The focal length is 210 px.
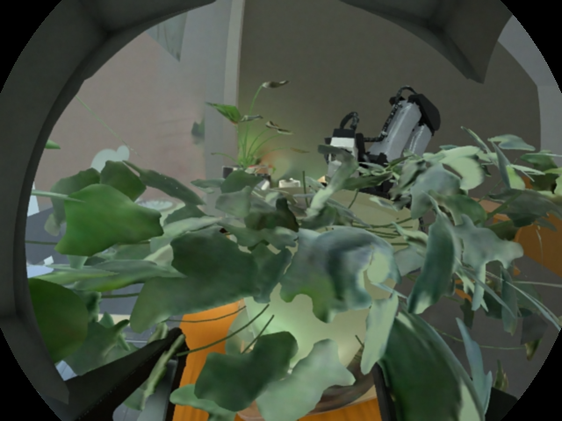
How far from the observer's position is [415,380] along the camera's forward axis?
21mm

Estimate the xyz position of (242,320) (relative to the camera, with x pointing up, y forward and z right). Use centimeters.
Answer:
(-14.8, 25.2, -5.1)

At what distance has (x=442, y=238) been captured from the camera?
41 mm

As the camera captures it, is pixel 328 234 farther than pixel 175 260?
Yes

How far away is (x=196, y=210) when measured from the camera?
0.10 metres

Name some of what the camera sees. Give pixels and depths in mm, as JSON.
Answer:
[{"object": "trailing green plant", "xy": [337, 294], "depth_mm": 46}]

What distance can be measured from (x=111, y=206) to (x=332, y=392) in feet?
0.81

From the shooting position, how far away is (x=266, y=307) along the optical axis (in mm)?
125

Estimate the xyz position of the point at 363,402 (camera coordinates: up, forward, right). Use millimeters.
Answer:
(-206, 146, 88)

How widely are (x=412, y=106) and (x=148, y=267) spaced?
0.52 metres

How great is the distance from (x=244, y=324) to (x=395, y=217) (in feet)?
0.74

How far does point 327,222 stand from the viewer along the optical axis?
0.09 metres

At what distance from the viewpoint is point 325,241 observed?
69mm

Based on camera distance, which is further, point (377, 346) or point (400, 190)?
point (400, 190)

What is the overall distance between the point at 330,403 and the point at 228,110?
926 mm

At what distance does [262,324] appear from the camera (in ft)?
0.47

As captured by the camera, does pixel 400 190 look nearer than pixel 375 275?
No

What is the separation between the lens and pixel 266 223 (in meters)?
0.09
